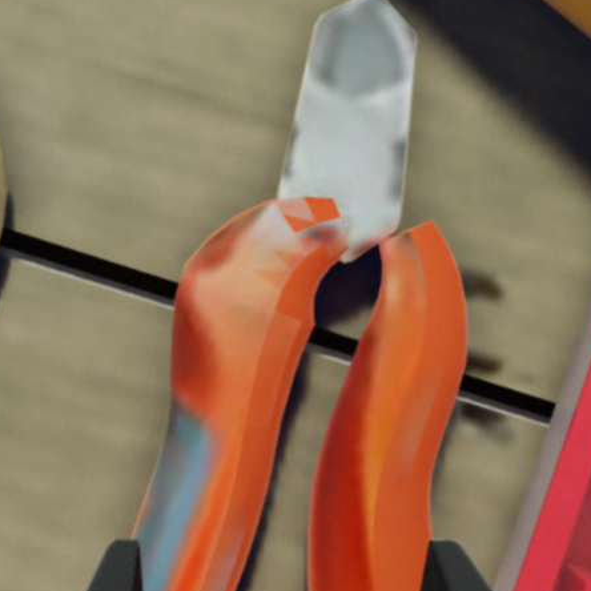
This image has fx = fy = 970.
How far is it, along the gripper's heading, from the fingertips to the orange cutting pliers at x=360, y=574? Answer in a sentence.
Ignoring sideways offset, the orange cutting pliers is ahead of the fingertips along the gripper's axis by 2.7 centimetres.
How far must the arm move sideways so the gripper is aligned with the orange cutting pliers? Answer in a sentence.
The left/right displacement of the orange cutting pliers relative to the tool tip is 1.6 centimetres right.
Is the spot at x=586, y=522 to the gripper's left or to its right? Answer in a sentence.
To line up with the spot at x=586, y=522, the gripper must shift right.
